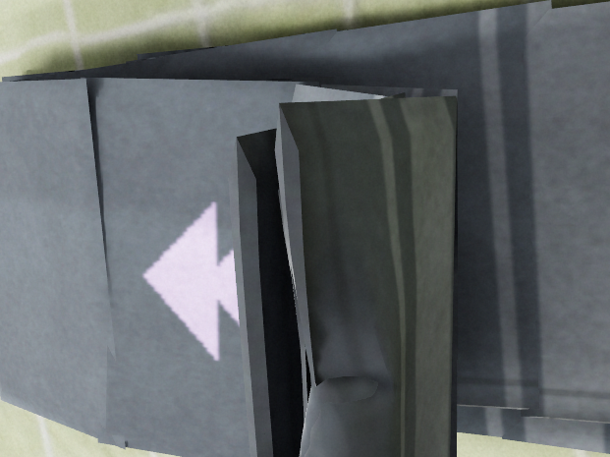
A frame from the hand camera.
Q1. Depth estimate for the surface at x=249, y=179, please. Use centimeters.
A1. 11.8 centimeters

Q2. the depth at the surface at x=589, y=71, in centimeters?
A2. 19.8 centimeters

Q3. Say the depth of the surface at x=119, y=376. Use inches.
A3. 9.8 inches

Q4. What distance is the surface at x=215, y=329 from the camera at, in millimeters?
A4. 235 millimeters

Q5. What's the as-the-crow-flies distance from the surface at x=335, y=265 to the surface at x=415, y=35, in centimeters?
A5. 11.6 centimeters

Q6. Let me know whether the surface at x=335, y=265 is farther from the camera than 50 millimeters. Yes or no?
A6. yes

